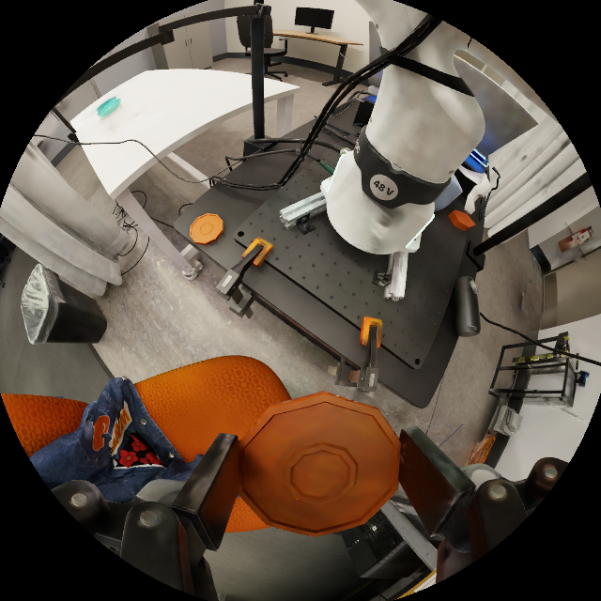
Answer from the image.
Of the black rounded cylinder at (463, 310) and the spot at (206, 367), the camera is closer to the black rounded cylinder at (463, 310).
The spot at (186, 115) lies at roughly 45.0 cm from the camera.
The camera is separated from the orange disc at (298, 451) by 6.1 cm.
The distance between the lens and the waste bin at (54, 301) is 50.5 cm.
